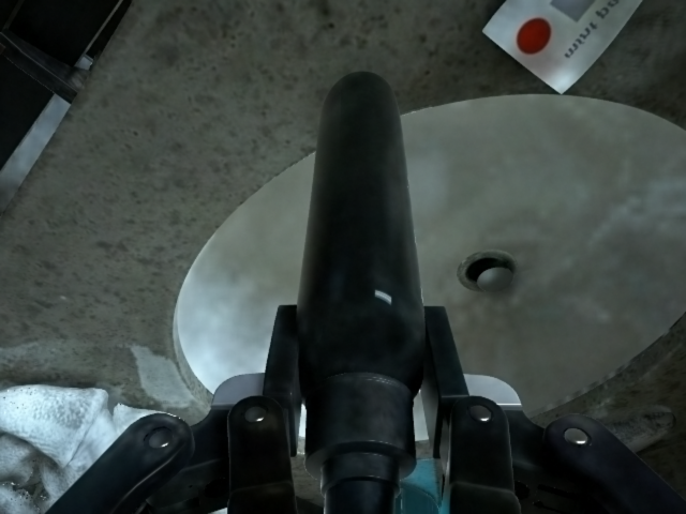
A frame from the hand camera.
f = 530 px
how far ahead along the gripper direction is the basin stopper
Answer:
33.4 centimetres
Tell me the sideways offset of the basin stopper relative to the end effector.
Answer:
Right by 15.0 centimetres
